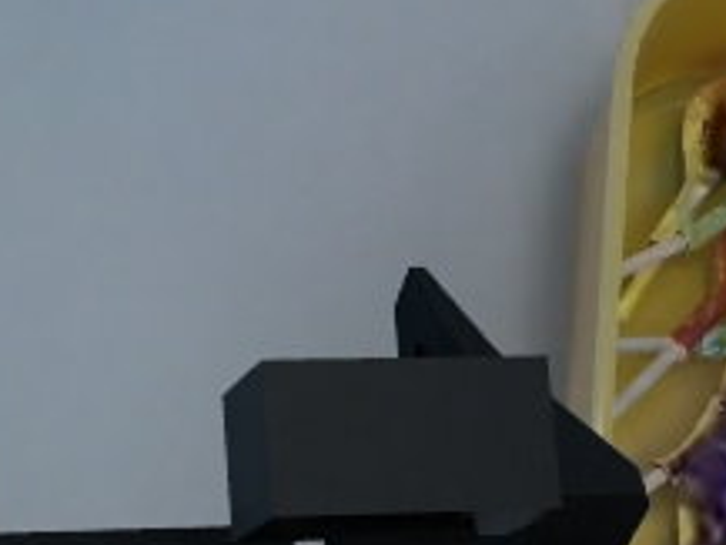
### depth from camera for the dark red lollipop at (714,118)
27.4 in.

### What distance separates the spot at (71,539) from the camera?
16.1 in.

### If you stretched a string from the dark red lollipop at (714,118) straight to the spot at (697,359), how long would it be?
2.6 in.

### Which lies at the greater depth: the spot at (697,359) or the spot at (567,503)?
The spot at (697,359).

### Tell me the distance from the camera to the spot at (717,325).
27.1 in.

### If I drew a straight line from the spot at (71,539) to the spot at (567,503), how long would it be?
3.4 in.

### Between the spot at (436,369) and the spot at (720,309), what's closest to the camera?
The spot at (436,369).

